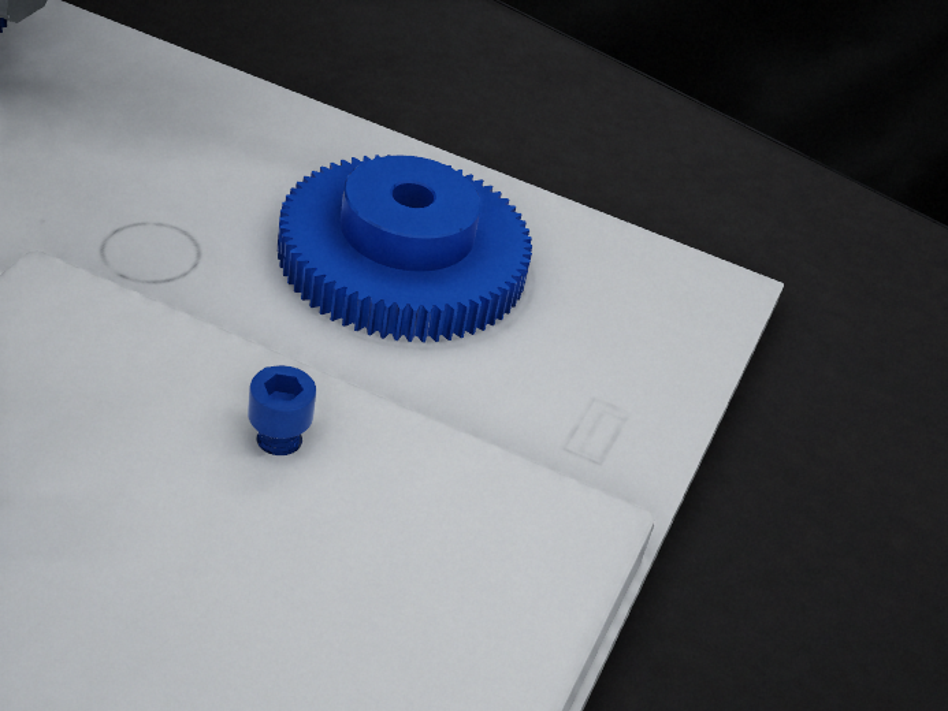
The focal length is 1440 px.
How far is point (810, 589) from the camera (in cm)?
31.7
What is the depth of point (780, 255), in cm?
40.8
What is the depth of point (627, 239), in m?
0.386
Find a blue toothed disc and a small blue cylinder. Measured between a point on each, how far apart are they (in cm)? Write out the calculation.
Blue toothed disc: pixel (442, 276), depth ~ 34.5 cm
Small blue cylinder: pixel (275, 398), depth ~ 28.5 cm
Gap in the image plane ~ 4.1 cm
Depth gap = 34.5 - 28.5 = 6.0 cm
Total distance = sqrt(gap in the image plane**2 + depth gap**2) = sqrt(4.1**2 + 6.0**2) = 7.3 cm
